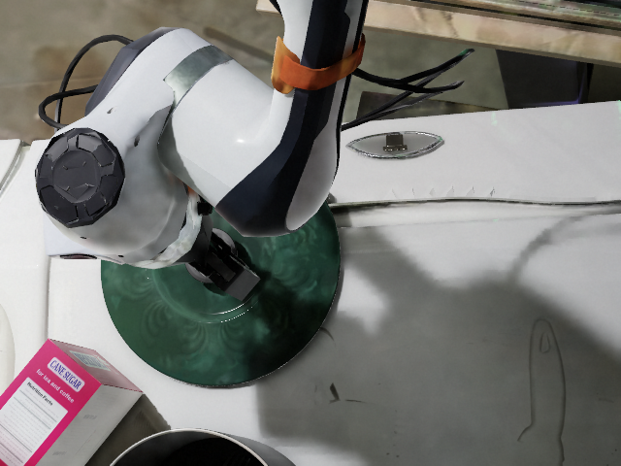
Operator: Between the spot at pixel x=477, y=269 and the spot at pixel x=295, y=247, what's the distance? Give it in m.
Robot: 0.17 m.
Operator: does the spot at pixel x=353, y=268 sit further than 0.66 m away from the lens
Answer yes or no.
Robot: Yes.
Operator: What's the depth of the spot at pixel x=4, y=220 in this frame? Give it in m.
Robot: 1.47 m.
Operator: Does the spot at pixel x=295, y=247 fall at a range of less than 0.8 m from the camera? Answer yes or no.
Robot: No.
Operator: Who is nearer to the camera, the spot at pixel x=477, y=269 or the spot at pixel x=403, y=7?
Robot: The spot at pixel x=477, y=269.
Operator: Where along the depth axis is the spot at pixel x=215, y=11, counting from the camera? Give it in m.
Robot: 2.44 m.
